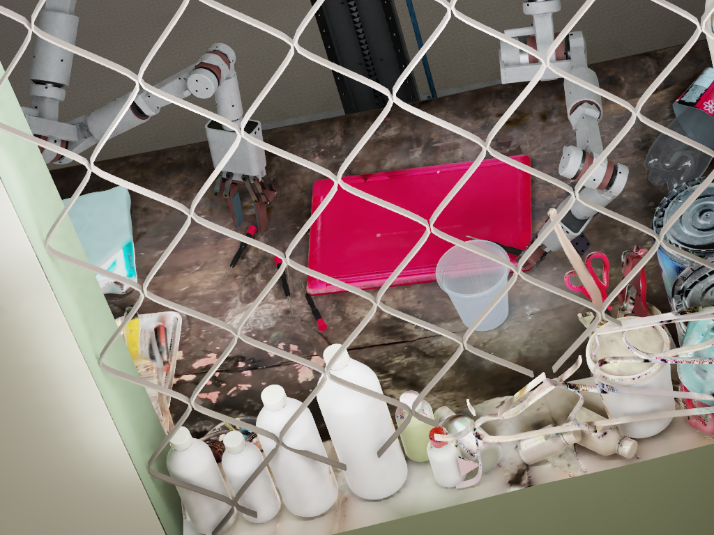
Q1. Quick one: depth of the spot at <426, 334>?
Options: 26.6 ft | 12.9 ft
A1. 12.9 ft

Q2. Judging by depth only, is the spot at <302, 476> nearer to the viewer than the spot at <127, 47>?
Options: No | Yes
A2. Yes

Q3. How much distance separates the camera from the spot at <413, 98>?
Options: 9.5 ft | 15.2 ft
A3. 15.2 ft

